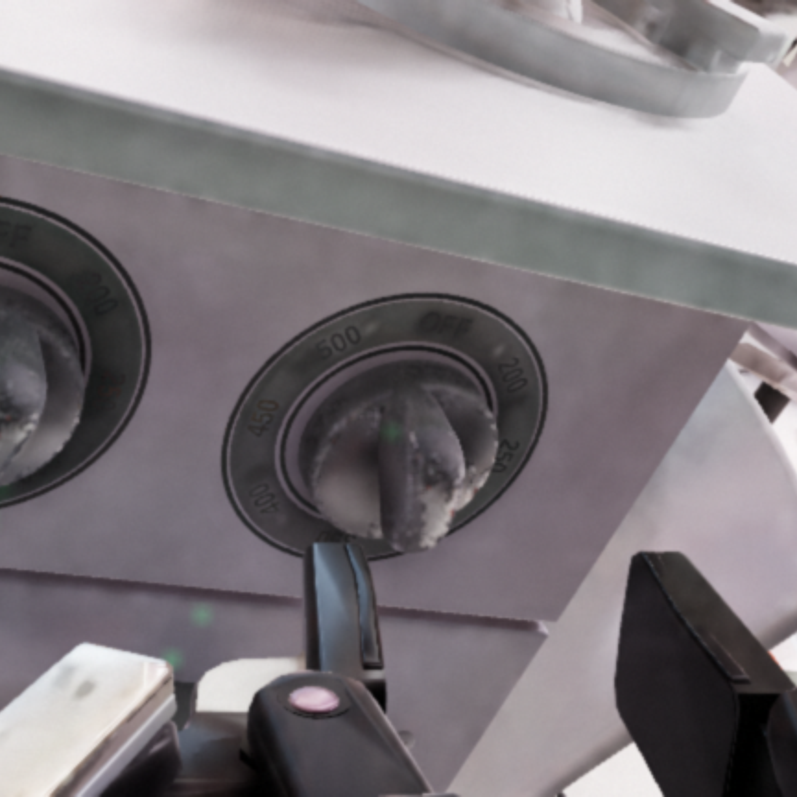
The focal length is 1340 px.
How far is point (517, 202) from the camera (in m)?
0.203
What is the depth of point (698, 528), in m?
0.409
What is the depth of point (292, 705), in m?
0.119
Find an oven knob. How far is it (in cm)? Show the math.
Pixel: (397, 486)
Opposite edges: (339, 527), (457, 368)
Size in pixels = sqrt((457 - 339)^2 + (527 - 368)^2) = 198 px
Actual size: about 3.4 cm
Depth = focal length * actual size / size in pixels = 1340 * 3.4 / 198 = 23.0 cm
